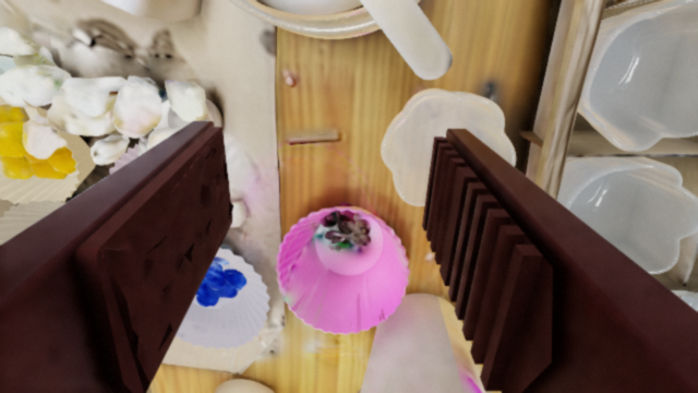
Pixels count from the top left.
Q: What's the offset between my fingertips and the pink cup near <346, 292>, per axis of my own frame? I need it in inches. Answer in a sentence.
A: Seen from the gripper's frame, the fingertips reach the pink cup near <346, 292> by moving 0.2 in to the right, 5.0 in down and 4.6 in forward.
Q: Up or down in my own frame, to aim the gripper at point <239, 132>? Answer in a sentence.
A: To aim directly at point <239, 132>, the end effector must shift, in its own frame, down.
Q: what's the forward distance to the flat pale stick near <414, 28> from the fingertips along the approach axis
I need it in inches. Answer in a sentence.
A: The approach-axis offset between the TCP and the flat pale stick near <414, 28> is 1.5 in.
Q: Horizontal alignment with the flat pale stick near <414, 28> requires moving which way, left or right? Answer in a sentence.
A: To line up with the flat pale stick near <414, 28>, the gripper must shift right.
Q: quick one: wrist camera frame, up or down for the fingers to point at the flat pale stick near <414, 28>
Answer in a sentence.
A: In my own camera frame, to point at the flat pale stick near <414, 28> I have to go up.
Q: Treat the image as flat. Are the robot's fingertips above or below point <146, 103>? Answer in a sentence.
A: The robot's fingertips appear below point <146, 103> in the image.
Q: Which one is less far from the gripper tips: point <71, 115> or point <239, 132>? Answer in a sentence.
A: Of point <71, 115> and point <239, 132>, the one the claw is nearest to is point <239, 132>.
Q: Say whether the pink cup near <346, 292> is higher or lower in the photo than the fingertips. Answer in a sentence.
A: The pink cup near <346, 292> is lower in the photo.
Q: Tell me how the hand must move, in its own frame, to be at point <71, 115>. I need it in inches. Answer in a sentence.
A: The fingertips will meet point <71, 115> after a gripper-frame move of 5.2 in to the left, 0.6 in down and 4.7 in forward.
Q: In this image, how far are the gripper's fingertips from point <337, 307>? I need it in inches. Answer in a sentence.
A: Measured from the fingertips, point <337, 307> is 6.7 in away.
